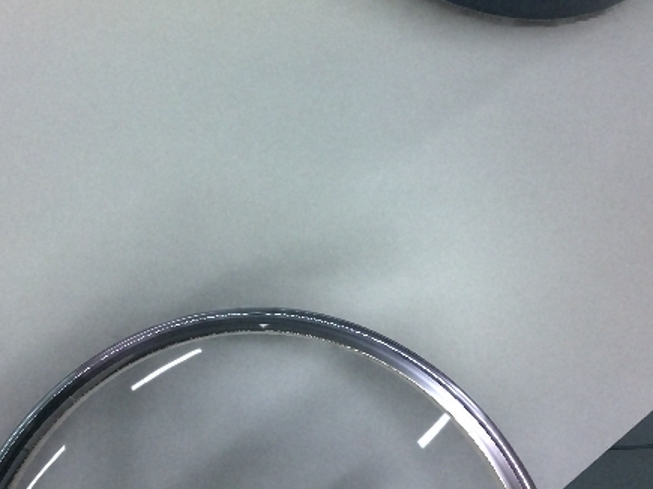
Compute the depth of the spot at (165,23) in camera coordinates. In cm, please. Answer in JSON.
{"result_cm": 23.5}

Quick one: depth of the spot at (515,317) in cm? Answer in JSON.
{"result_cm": 23.6}

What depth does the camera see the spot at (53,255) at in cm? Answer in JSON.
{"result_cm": 21.4}

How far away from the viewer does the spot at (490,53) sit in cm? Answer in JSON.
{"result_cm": 25.2}

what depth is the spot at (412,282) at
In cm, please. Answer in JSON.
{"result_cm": 23.2}

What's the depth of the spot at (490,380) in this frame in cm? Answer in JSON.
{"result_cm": 23.0}

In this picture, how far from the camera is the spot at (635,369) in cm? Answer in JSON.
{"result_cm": 23.9}

